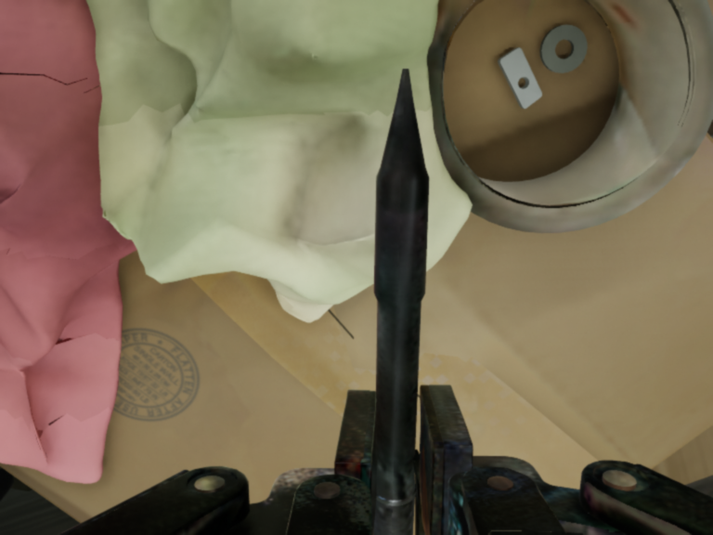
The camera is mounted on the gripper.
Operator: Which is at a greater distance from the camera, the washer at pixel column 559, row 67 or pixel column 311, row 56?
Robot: The washer at pixel column 559, row 67.
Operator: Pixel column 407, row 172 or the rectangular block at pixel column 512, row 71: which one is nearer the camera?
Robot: Pixel column 407, row 172.
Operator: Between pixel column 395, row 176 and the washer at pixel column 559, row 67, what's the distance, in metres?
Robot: 0.163 m.
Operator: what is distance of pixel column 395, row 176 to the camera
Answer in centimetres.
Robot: 12.0 cm.
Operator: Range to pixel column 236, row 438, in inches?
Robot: 11.7 in.
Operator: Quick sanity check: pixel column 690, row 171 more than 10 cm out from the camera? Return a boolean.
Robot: True
